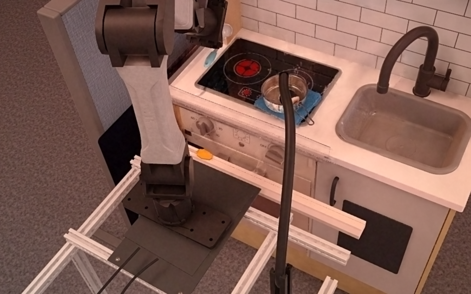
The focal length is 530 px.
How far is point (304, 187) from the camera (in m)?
1.170
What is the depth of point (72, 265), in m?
1.646
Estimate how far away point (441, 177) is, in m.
0.988
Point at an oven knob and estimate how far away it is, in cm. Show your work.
Pixel: (208, 125)
Endpoints: (200, 116), (208, 133)
Apparent span = sqrt((208 - 200)**2 + (133 - 116)**2) = 19 px
Physical span ~ 4.2 cm
Distance from the camera = focal length * physical span / apparent span = 530 * 4.2 / 19 = 117.2 cm
